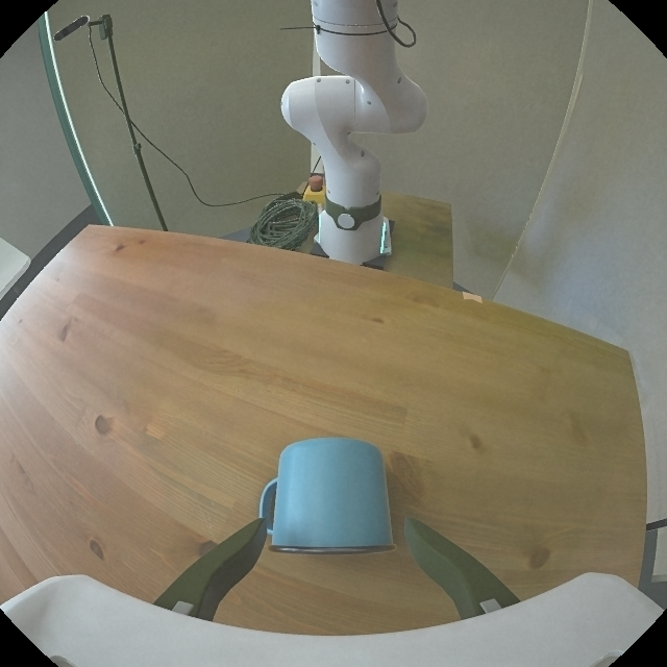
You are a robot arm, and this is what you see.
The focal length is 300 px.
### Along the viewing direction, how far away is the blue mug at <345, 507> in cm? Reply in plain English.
As far as I can tell, the blue mug at <345, 507> is 15.8 cm from the camera.

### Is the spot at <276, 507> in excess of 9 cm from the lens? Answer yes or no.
yes

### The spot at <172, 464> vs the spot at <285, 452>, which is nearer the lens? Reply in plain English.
Checking the spot at <172, 464> against the spot at <285, 452>, the one with less depth is the spot at <285, 452>.

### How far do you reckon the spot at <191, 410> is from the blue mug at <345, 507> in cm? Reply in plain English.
The distance separating the spot at <191, 410> and the blue mug at <345, 507> is roughly 20.0 cm.

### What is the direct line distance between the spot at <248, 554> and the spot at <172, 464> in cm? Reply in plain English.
A straight line from the spot at <248, 554> to the spot at <172, 464> would be 17.6 cm long.

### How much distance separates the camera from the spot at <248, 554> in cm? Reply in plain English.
The camera is separated from the spot at <248, 554> by 11.5 cm.

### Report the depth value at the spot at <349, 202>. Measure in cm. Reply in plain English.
The spot at <349, 202> sits 53.0 cm from the camera.

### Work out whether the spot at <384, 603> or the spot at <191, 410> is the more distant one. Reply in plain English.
Of the two, the spot at <384, 603> and the spot at <191, 410>, the farther is the spot at <191, 410>.

